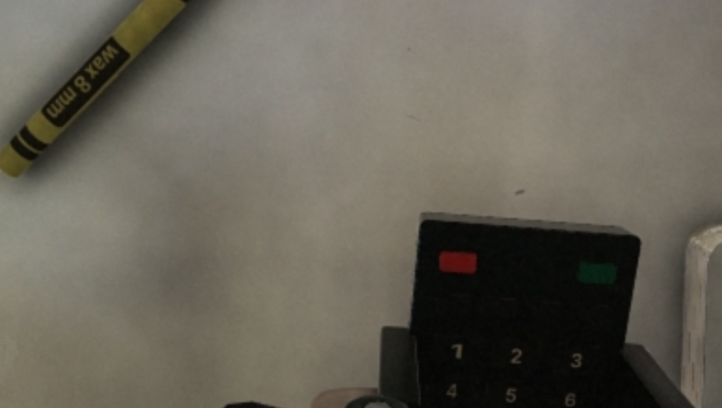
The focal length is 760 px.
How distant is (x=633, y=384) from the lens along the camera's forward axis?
0.147 m

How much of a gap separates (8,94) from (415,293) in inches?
5.05

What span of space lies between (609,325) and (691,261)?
2.67 inches

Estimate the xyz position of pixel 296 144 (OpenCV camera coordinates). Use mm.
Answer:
(-18, -16, 209)

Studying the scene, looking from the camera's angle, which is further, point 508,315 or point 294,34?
point 294,34

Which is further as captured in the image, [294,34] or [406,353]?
[294,34]

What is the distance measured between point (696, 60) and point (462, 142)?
0.214ft

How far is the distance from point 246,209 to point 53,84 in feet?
0.204

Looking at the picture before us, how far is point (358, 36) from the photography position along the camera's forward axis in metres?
0.203

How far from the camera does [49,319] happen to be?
0.221 meters

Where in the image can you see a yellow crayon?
(160, 13)

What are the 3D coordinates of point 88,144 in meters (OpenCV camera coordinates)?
(-0.075, -0.016, 0.209)

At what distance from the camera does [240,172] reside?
0.211 meters

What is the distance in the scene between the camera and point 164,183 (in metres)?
0.212

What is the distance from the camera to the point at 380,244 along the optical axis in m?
0.215

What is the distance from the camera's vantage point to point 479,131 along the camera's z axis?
0.208m

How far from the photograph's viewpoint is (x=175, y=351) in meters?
0.222
